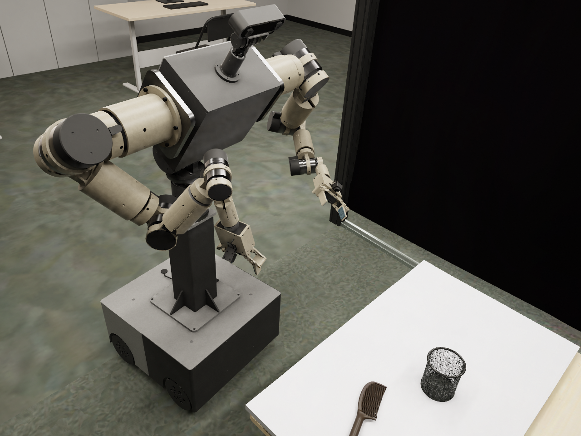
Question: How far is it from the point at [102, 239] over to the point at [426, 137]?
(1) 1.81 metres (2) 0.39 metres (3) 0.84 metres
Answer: (1) 1.81 metres

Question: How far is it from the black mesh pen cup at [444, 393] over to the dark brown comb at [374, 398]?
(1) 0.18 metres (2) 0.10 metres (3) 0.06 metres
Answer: (1) 0.18 metres

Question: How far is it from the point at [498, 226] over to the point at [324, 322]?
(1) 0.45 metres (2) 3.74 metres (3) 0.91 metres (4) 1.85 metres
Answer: (3) 0.91 metres

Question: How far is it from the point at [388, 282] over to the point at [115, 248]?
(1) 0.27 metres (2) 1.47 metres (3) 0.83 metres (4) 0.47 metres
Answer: (2) 1.47 metres

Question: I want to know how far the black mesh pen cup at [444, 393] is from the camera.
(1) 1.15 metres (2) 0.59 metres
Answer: (1) 1.15 metres

